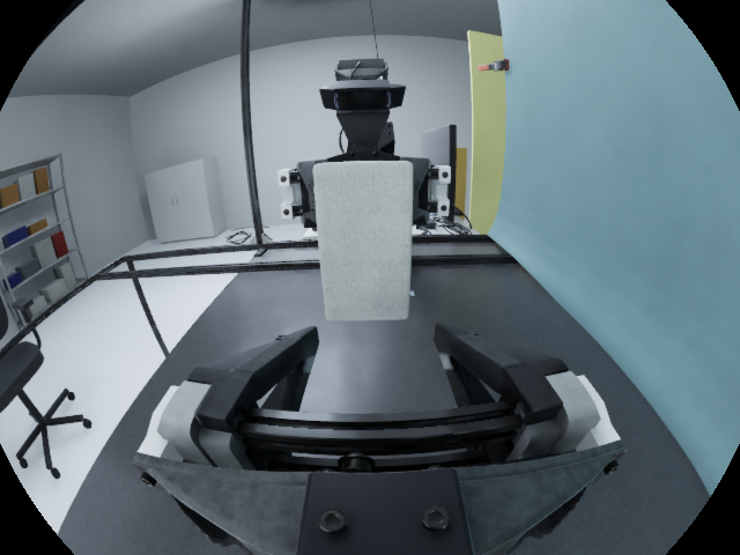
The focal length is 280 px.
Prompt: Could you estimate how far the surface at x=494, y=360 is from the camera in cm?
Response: 8.5

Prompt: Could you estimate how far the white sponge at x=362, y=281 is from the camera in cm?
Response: 17.8

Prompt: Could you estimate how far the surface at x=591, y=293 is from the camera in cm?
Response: 38.2

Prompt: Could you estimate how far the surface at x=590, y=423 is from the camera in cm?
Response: 5.6

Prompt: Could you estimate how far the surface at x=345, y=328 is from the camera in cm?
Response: 43.6

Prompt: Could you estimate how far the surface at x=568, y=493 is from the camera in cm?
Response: 3.8

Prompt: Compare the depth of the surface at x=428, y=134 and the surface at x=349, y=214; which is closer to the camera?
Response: surface at x=349, y=214

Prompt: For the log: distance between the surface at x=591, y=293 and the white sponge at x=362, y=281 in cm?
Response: 44.3

